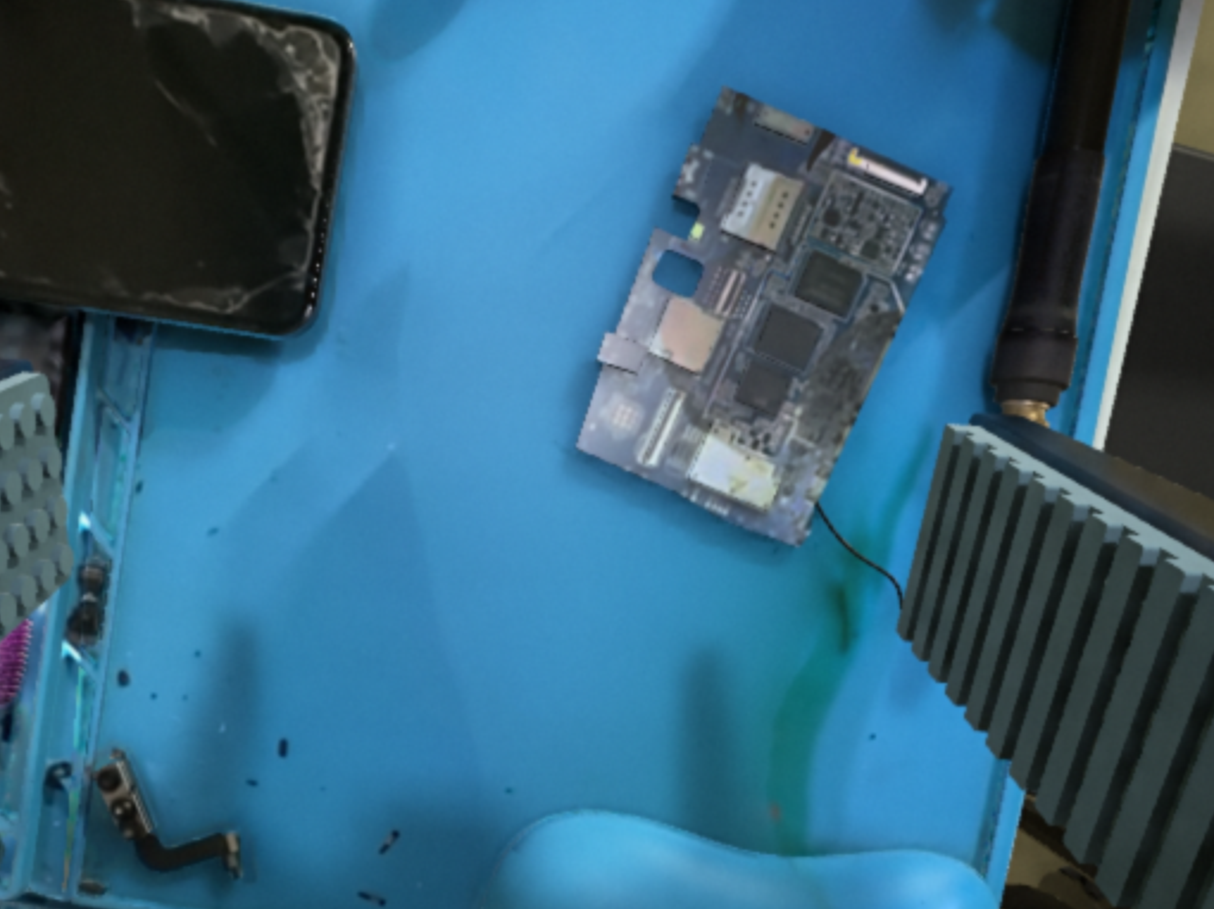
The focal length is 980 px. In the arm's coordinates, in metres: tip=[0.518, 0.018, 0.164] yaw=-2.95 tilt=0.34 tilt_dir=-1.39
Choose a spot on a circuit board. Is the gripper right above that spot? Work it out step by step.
Circuit board: pixel (741, 358)
Spot straight below the gripper: (496, 494)
Offset right in the image ≈ 0.057 m
Offset up in the image ≈ 0.036 m
Image right, in the arm's axes = (cos(yaw), sin(yaw)) = (cos(-2.95), sin(-2.95)) = (-0.982, -0.190)
Image up, in the arm's axes = (-sin(yaw), cos(yaw)) = (0.190, -0.982)
Move = offset right × image right + offset up × image up = 0.057 × (-0.982, -0.190) + 0.036 × (0.190, -0.982) = (-0.049, -0.046) m
Target = tip + move = (0.518, 0.018) + (-0.049, -0.046) = (0.469, -0.028) m
Length of the move = √((-0.049)² + (-0.046)²) = 0.067 m
Lined up (within 0.02 m)? 0.067 ≥ 0.02, so no
